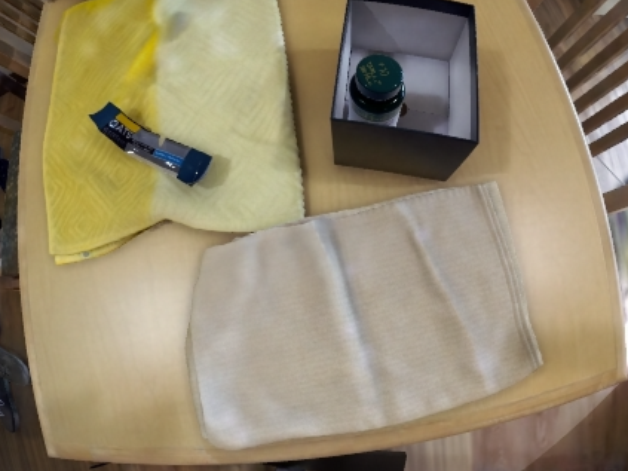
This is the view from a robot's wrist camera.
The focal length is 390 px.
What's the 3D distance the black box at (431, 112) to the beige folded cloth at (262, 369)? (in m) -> 0.323
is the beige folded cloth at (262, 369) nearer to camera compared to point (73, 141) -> yes
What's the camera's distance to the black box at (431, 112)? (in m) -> 0.402
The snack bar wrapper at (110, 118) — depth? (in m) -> 0.386
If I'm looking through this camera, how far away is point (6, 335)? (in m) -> 1.204
